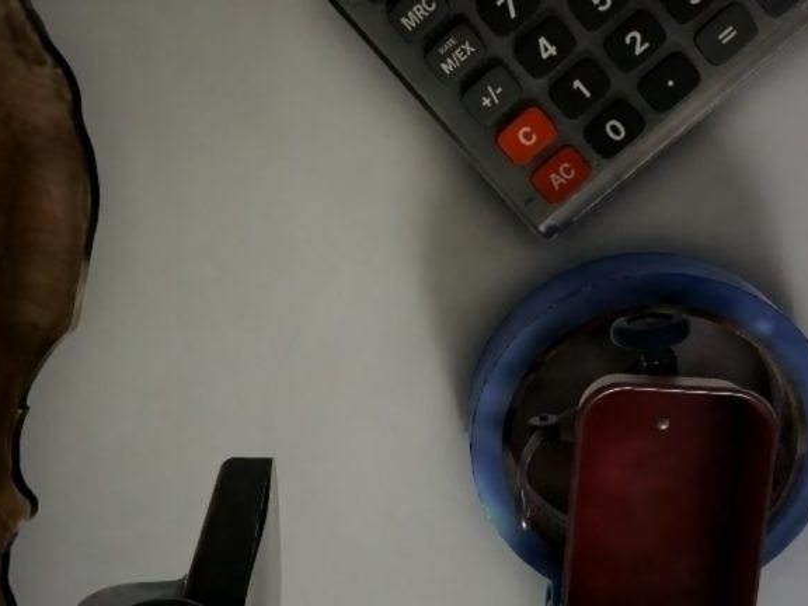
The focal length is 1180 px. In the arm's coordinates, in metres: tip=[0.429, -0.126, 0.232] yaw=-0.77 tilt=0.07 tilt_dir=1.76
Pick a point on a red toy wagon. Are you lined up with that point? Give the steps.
Red toy wagon: pixel (681, 445)
Where the gripper would land: (511, 230)
Gap right in the picture ≈ 0.045 m
Gap up in the picture ≈ -0.052 m
Picture right, in the arm's axes = (cos(yaw), sin(yaw)) = (cos(-0.77), sin(-0.77)) = (0.718, -0.696)
Picture up, in the arm's axes = (-sin(yaw), cos(yaw)) = (0.696, 0.718)
Move = gap right × picture right + gap up × picture up = 0.045 × (0.718, -0.696) + (-0.052) × (0.696, 0.718) = (-0.004, -0.069) m
Target = tip + move = (0.429, -0.126) + (-0.004, -0.069) = (0.425, -0.195) m
Length of the move = √((-0.004)² + (-0.069)²) = 0.069 m
Lined up (within 0.02 m)? 0.069 ≥ 0.02, so no
